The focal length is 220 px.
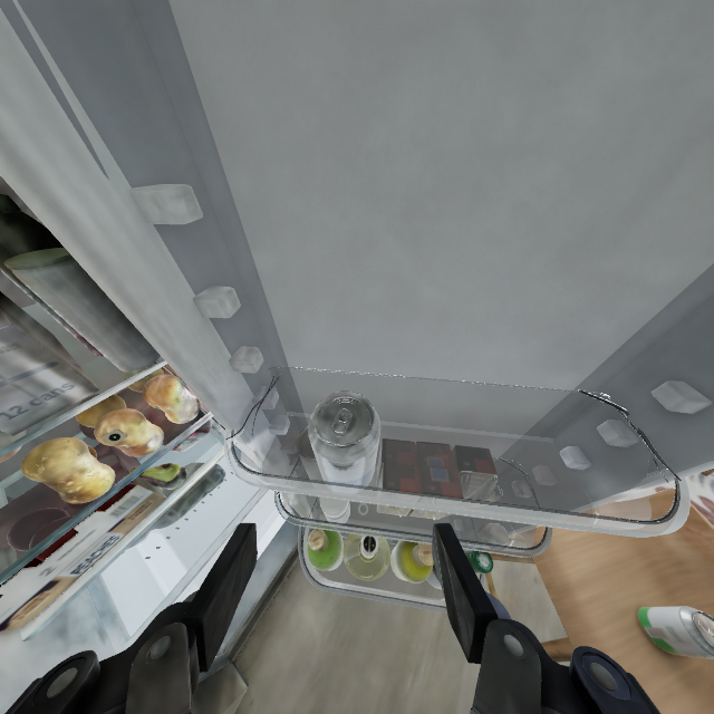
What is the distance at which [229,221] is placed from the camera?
6.49 inches

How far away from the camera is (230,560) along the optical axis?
3.39 inches

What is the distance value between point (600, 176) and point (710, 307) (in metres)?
0.14

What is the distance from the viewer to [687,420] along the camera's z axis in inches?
6.93

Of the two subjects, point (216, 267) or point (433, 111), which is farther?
point (216, 267)

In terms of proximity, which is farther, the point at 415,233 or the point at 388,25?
the point at 415,233

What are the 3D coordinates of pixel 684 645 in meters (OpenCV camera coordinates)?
(0.640, 0.564, 0.427)

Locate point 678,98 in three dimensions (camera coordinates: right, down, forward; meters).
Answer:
(0.158, -0.127, 0.107)

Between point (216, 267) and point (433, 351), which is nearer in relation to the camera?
point (216, 267)

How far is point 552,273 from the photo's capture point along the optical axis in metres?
0.17

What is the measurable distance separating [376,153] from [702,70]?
0.15 meters

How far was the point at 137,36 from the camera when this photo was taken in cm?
10.5

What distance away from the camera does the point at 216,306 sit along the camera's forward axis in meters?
0.16

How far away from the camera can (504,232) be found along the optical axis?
0.503ft

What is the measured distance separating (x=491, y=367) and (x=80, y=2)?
34.1cm

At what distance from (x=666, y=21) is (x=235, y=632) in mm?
1401

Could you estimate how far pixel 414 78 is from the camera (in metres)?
0.11
